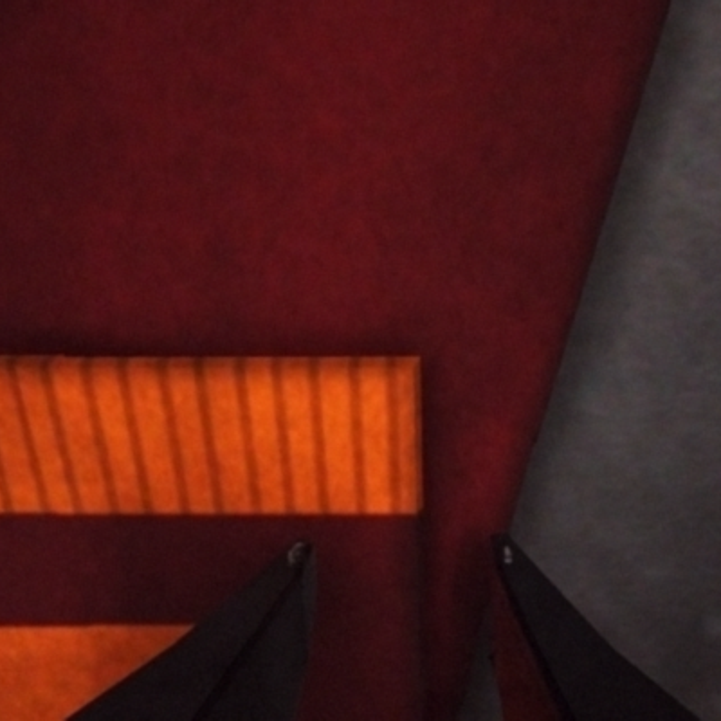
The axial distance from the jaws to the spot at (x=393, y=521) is 1.5 cm.
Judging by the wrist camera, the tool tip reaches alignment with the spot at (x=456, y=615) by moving down.
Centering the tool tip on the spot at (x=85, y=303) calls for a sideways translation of 5.7 cm to the left.
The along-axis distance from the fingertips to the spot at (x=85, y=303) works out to 1.8 cm.
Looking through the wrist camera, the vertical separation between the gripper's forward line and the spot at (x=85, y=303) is 4.3 cm up.
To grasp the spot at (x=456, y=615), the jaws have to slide right.
